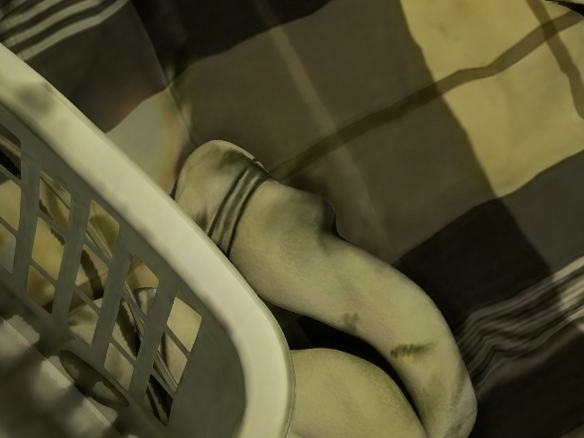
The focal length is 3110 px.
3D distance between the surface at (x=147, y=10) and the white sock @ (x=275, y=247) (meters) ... 0.17
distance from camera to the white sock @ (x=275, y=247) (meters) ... 1.81
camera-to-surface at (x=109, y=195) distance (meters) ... 1.62
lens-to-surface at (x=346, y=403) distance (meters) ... 1.79
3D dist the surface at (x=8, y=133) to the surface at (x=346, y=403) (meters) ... 0.27
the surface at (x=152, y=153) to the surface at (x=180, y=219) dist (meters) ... 0.26
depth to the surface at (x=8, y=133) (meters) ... 1.87
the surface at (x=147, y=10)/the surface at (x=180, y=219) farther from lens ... surface at (x=147, y=10)
